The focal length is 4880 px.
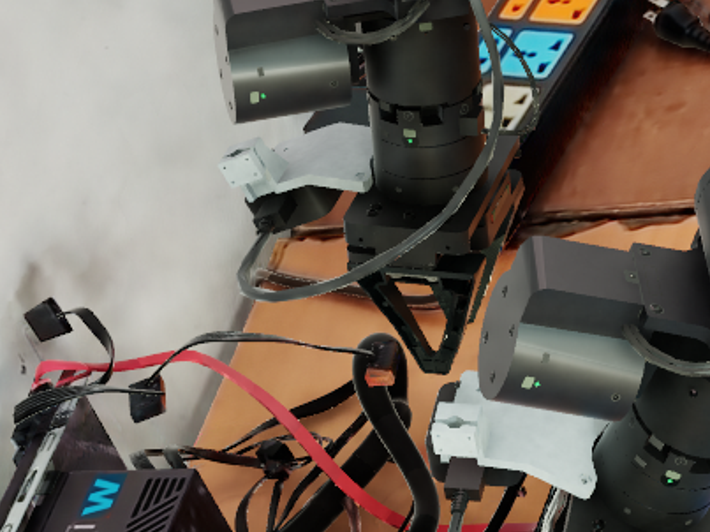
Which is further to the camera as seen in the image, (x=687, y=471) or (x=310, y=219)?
(x=310, y=219)

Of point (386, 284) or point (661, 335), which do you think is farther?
point (386, 284)

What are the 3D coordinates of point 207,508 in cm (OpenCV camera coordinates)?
(-7.7, 12.7, 255.4)

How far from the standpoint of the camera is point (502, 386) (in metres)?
2.06

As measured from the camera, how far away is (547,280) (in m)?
2.05

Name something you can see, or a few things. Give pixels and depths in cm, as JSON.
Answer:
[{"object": "black power cord", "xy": [687, 30], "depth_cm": 289.2}, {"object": "red sata cable", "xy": [340, 476], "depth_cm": 266.3}]

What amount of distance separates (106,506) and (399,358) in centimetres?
18.3

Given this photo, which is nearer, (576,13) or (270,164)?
(270,164)

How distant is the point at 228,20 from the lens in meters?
2.35

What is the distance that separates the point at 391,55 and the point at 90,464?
37.5 centimetres

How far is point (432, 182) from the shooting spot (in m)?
2.41

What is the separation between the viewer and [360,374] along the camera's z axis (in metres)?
2.67

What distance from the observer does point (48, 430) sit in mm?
2595

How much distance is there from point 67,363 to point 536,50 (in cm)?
42.9

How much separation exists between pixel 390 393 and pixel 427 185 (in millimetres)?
324

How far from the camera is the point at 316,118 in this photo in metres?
2.86

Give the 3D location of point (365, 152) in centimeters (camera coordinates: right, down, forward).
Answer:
(0.5, -5.7, 245.1)

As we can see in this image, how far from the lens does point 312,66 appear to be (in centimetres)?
236.7
